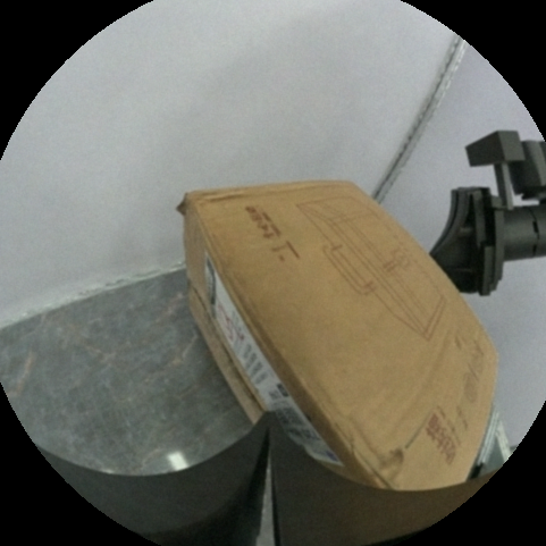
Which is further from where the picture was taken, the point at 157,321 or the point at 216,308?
the point at 157,321

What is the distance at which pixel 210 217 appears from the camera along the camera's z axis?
4.22 inches

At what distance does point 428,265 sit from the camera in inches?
5.71

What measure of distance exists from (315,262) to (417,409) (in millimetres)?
92

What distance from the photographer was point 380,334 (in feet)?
0.289

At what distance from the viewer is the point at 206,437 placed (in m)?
0.168

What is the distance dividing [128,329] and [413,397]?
0.964 ft

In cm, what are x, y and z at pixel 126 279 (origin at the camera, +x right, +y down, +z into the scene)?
(-23.7, 1.1, 27.4)

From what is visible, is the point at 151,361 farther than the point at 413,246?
Yes

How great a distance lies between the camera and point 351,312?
94 millimetres

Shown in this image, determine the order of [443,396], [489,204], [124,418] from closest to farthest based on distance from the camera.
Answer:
[443,396] → [489,204] → [124,418]

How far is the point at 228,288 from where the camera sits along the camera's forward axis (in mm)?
84

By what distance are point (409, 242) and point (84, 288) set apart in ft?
1.431

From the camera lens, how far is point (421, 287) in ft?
0.393

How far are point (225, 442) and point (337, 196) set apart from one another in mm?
275

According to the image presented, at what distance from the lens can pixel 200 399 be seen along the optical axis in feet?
0.639

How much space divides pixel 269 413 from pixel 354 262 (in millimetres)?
97

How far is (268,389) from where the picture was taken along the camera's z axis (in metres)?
0.090

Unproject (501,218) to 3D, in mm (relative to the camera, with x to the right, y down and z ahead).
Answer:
(190, -45, 89)

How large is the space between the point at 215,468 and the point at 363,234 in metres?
0.149

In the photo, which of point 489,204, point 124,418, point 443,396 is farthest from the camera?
point 124,418

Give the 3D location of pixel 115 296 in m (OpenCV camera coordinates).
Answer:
(-0.227, 0.035, 0.234)

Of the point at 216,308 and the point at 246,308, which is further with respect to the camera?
the point at 216,308
